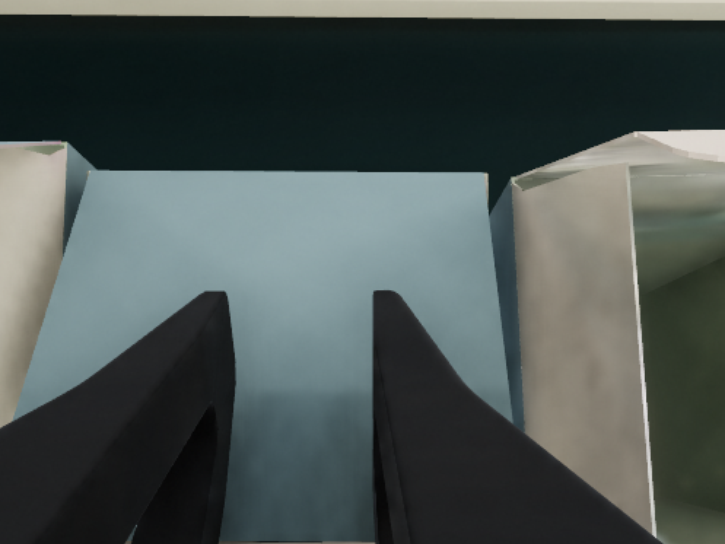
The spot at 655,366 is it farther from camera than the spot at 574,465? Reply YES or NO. YES
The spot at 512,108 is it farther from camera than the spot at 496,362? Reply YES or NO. YES
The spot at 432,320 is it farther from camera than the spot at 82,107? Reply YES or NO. NO
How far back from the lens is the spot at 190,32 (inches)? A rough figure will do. Around 14 inches
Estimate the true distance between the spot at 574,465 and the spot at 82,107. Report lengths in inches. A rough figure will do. Around 10 inches
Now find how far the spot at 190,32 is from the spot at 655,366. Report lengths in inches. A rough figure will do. Around 8 inches
